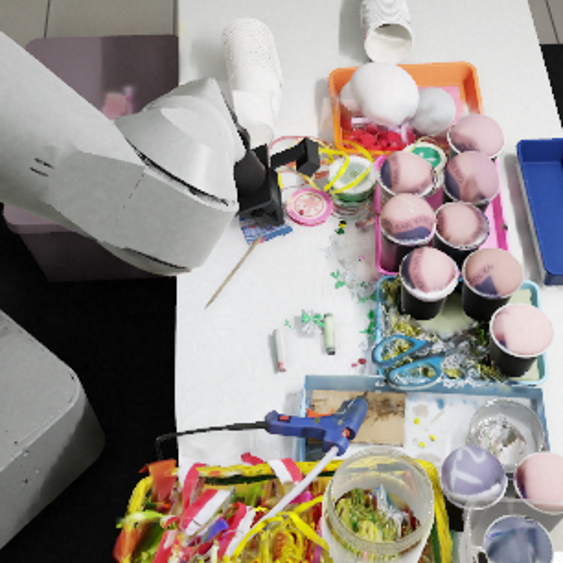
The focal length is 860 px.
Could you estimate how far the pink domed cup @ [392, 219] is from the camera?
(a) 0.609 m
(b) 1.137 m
(b) 1.137 m
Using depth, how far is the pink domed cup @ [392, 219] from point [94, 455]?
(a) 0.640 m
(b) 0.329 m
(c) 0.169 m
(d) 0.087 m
(a) 0.640 m
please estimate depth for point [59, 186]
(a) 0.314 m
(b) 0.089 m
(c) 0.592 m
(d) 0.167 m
(c) 0.592 m
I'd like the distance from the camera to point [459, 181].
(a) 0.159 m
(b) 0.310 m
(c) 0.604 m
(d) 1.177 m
(d) 1.177 m
